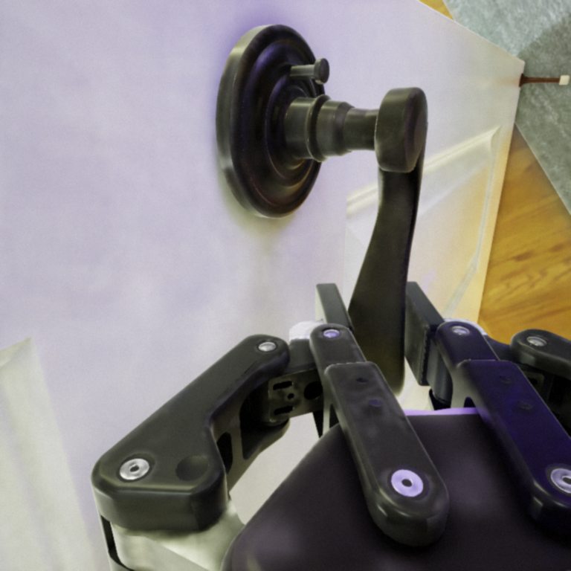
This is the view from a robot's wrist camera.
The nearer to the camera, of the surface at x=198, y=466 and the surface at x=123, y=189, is the surface at x=198, y=466.
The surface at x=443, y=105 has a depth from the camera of 0.372 meters.
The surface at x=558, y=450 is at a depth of 0.075 meters.
